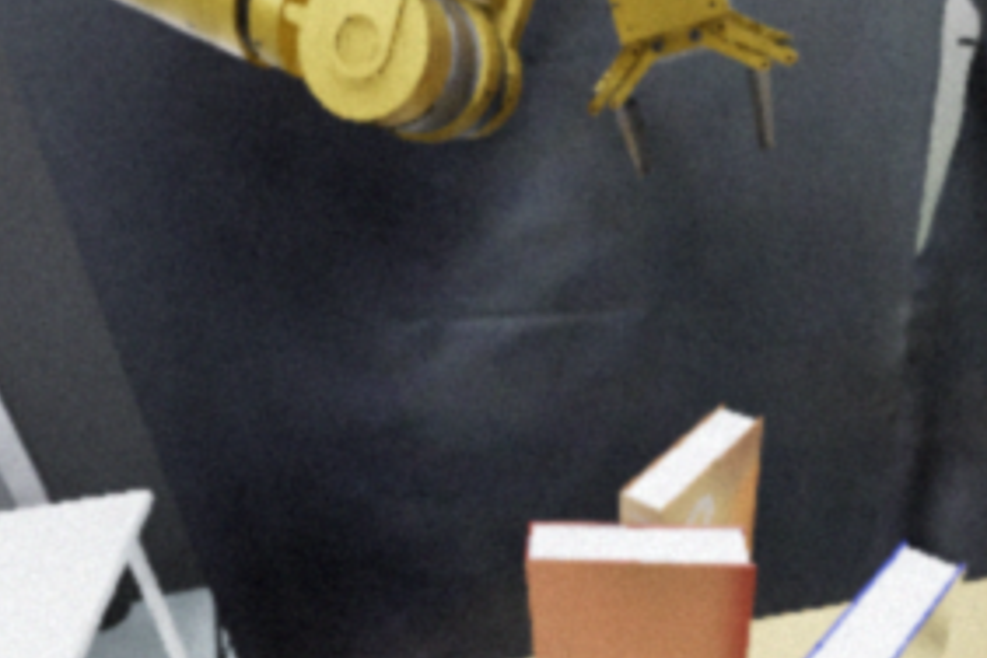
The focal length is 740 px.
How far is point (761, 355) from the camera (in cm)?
97.4
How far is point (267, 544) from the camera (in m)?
1.113
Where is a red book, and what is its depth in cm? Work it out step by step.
Position in the image: (628, 628)
Edges: (535, 651), (748, 656)
Span in the image = sqrt((748 - 535)^2 + (656 - 651)^2) = 213 px
Physical span: about 15.8 cm
Distance = focal length * physical span / span in the image = 740 * 15.8 / 213 = 54.9 cm
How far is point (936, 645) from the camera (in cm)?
49.6
